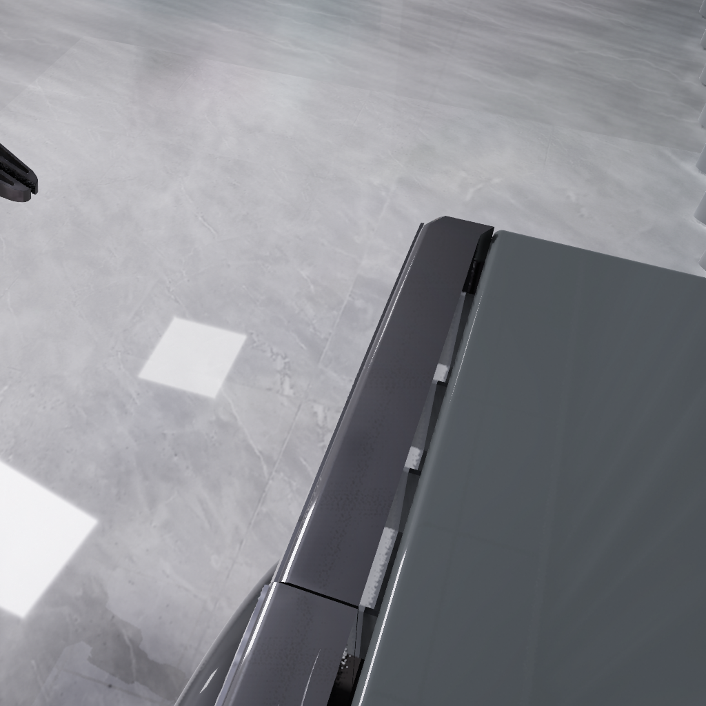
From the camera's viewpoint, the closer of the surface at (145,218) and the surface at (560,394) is the surface at (560,394).
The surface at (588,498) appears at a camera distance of 27.1 cm.
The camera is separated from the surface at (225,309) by 145.5 cm.
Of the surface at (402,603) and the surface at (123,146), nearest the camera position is the surface at (402,603).
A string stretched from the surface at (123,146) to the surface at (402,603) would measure 178.1 cm.
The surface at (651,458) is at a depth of 28.3 cm.
